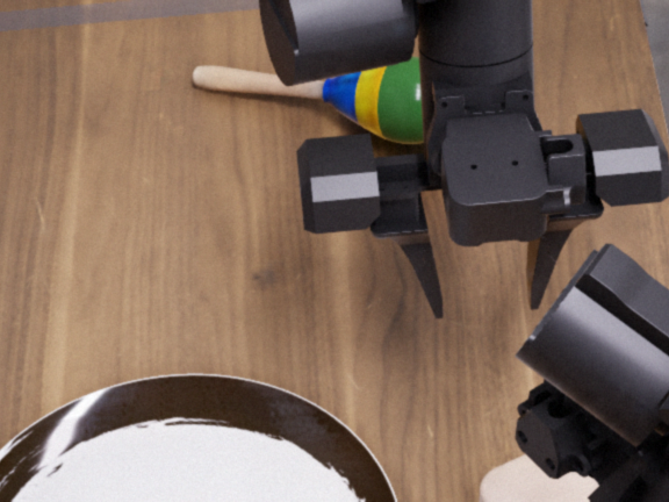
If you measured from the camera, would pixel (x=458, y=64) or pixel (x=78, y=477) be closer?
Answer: pixel (x=458, y=64)
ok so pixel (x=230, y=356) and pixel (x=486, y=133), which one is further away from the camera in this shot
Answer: pixel (x=230, y=356)
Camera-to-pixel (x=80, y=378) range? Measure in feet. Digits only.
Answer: 4.1
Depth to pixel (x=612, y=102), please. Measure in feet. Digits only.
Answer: 4.6
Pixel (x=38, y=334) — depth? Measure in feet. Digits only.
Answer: 4.2
